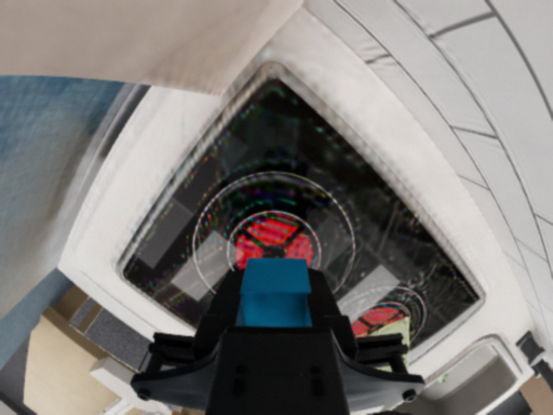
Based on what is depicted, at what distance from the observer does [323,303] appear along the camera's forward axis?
107mm

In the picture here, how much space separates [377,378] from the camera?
71mm

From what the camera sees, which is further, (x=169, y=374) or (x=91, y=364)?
(x=91, y=364)

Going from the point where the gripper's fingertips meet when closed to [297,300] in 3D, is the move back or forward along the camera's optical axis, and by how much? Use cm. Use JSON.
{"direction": "back", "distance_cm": 2.4}

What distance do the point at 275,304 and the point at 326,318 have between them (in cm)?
2.5

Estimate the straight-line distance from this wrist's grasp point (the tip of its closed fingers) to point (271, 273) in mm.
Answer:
16

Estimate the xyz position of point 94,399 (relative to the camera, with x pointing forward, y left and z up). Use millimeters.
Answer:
(313, 298, -314)

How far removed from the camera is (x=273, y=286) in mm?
116

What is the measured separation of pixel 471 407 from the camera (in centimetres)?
31.4

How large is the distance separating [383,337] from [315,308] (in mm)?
31

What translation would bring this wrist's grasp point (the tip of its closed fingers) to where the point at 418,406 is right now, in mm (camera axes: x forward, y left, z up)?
(187, -225, -273)

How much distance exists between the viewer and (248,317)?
0.379 feet

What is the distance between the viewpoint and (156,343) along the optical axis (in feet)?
0.316

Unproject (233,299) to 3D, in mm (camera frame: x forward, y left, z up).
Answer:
(109, 17, -38)

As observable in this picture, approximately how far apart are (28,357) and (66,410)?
178mm

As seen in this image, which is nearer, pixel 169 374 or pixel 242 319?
pixel 169 374

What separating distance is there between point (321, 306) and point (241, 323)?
1.31 inches

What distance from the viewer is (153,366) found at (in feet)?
0.274

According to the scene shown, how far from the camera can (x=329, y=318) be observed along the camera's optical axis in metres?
0.097

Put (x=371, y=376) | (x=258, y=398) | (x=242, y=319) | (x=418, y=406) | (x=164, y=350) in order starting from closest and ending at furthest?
(x=258, y=398) < (x=371, y=376) < (x=164, y=350) < (x=242, y=319) < (x=418, y=406)

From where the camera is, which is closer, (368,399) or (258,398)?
(258,398)

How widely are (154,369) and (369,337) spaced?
8.3 centimetres

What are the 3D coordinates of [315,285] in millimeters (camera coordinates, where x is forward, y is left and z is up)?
(118, -17, -34)

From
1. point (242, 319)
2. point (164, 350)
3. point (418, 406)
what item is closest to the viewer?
point (164, 350)

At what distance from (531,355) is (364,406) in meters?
0.338

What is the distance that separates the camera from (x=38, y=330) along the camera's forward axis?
259 mm

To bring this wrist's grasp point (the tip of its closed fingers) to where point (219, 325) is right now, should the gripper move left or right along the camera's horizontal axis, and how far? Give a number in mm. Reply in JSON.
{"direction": "left", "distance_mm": 20}
